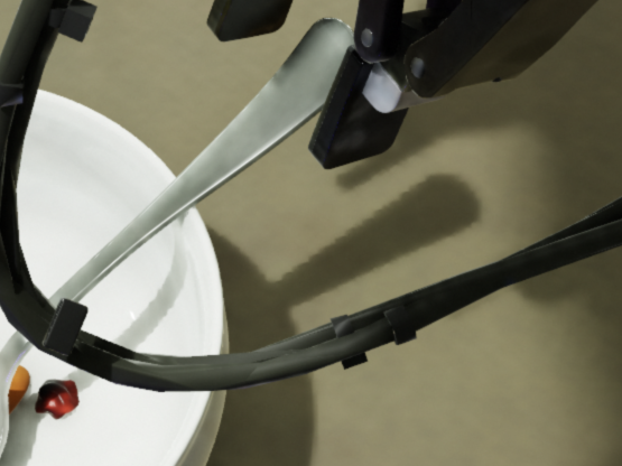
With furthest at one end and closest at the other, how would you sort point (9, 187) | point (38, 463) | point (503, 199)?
point (503, 199) > point (38, 463) > point (9, 187)

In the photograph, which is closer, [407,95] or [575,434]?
[407,95]

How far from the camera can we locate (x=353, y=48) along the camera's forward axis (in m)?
0.551

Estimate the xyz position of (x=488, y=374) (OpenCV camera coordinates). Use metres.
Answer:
(0.051, 0.041, 0.649)

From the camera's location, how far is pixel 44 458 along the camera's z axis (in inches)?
24.79

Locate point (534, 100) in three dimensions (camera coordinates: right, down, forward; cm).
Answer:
(6.9, -4.1, 70.0)

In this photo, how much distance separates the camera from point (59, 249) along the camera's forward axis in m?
0.654

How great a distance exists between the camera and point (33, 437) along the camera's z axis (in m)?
0.634

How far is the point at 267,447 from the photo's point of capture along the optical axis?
2.105 ft

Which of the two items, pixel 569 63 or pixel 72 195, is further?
pixel 569 63

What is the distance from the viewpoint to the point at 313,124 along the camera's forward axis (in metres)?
0.700

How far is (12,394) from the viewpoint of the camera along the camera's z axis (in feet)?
2.089

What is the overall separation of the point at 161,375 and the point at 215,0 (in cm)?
17.9

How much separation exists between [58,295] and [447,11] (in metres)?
0.136

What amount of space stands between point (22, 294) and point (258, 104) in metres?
0.186

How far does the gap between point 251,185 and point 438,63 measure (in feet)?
0.578

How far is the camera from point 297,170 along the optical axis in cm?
69.1
